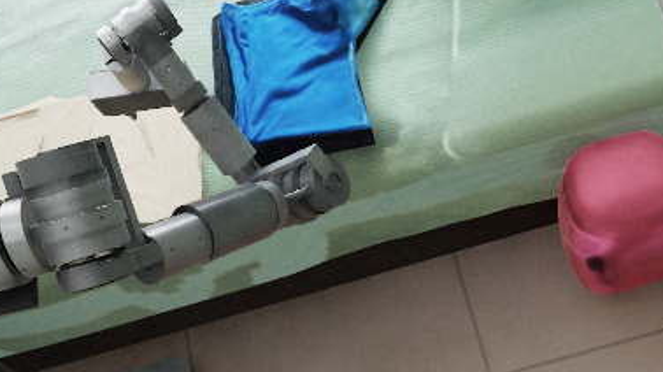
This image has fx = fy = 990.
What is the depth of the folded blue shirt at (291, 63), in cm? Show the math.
Real size ≈ 23.2 cm
Endpoints: (224, 71), (355, 57)
Apparent size = √((355 − 224)² + (71 − 57)²) = 132 px
Depth = focal length × real size ÷ apparent size = 990 × 23.2 ÷ 132 = 174.0 cm
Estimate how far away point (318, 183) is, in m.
1.391
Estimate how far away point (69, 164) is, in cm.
111.5
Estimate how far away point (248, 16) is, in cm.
174.5
